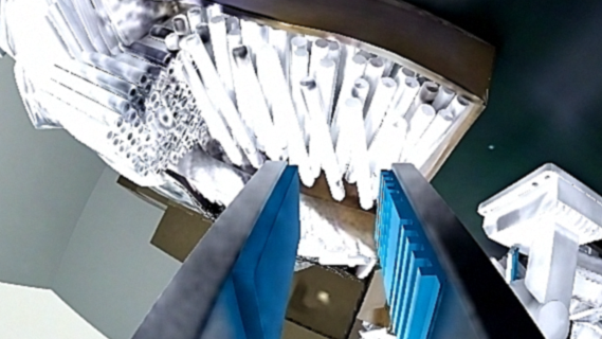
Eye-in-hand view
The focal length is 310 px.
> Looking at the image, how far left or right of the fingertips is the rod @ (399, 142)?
Should be 3.4 centimeters to the right.
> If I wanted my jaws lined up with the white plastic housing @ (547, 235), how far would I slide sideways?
About 18.4 centimeters to the right.
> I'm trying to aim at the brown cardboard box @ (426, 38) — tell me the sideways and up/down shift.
Approximately 4.7 centimeters to the right and 5.5 centimeters up.
